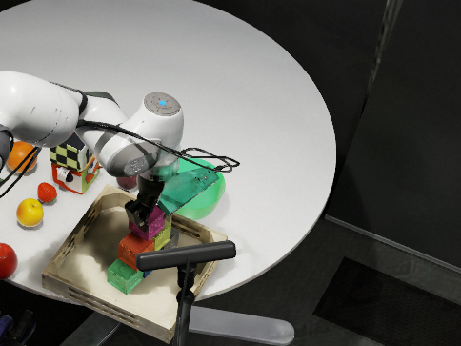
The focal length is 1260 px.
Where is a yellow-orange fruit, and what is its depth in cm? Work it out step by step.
Pixel: (30, 217)
Edge pixels: (30, 198), (30, 226)
Size in the image = 226 - 198 = 28 px
Real size ≈ 6.2 cm
Depth = focal length × real size / size in the image = 1260 × 6.2 / 28 = 279.0 cm
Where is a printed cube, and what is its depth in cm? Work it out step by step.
Pixel: (87, 176)
Edge pixels: (53, 179), (97, 176)
Size in the image = √((97 - 53)² + (179 - 176)²) = 44 px
Real size ≈ 9.7 cm
Depth = focal length × real size / size in the image = 1260 × 9.7 / 44 = 277.8 cm
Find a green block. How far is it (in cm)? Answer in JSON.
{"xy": [122, 275], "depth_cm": 265.2}
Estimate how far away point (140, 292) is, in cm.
269.3
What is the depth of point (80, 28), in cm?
317.3
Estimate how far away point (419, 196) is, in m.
3.631
